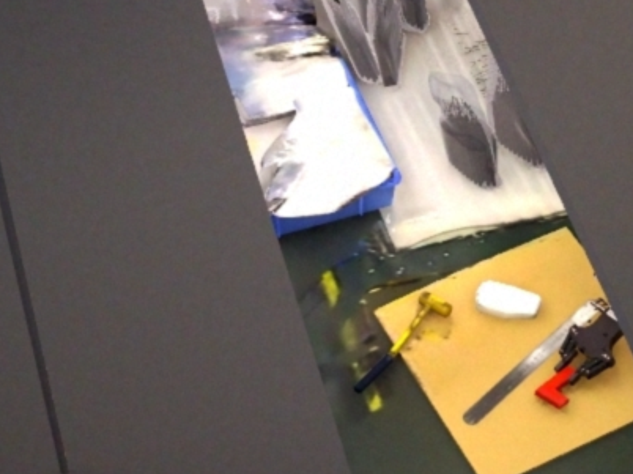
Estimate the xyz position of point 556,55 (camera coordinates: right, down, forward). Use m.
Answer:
(0.251, -0.189, 1.871)

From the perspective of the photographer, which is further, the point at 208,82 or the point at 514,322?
the point at 514,322

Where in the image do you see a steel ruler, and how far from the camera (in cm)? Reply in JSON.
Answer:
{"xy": [487, 400], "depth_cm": 288.4}

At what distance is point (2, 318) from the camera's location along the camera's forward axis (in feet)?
5.42

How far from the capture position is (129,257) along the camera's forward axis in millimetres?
1698

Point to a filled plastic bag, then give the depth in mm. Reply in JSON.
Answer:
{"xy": [340, 13], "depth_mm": 3252}

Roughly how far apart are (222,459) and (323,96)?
1.75 m

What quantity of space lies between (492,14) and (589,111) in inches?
6.86

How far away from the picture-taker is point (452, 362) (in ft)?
9.64

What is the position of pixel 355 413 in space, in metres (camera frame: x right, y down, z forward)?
(0.062, 0.283, 2.885)

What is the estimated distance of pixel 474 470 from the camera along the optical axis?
279.8cm

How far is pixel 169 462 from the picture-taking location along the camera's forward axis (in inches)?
60.65

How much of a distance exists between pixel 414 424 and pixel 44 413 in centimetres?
135.5

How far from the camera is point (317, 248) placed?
3.12m

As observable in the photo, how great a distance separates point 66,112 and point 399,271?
1325mm

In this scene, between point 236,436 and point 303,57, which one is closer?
point 236,436

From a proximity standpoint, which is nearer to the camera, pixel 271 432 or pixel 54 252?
pixel 271 432

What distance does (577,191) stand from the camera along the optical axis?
68.52 inches

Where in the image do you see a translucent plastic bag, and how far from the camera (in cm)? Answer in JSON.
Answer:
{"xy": [388, 11], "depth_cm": 331.9}

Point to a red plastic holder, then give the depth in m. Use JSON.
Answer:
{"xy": [547, 389], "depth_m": 2.869}

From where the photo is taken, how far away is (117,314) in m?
1.65
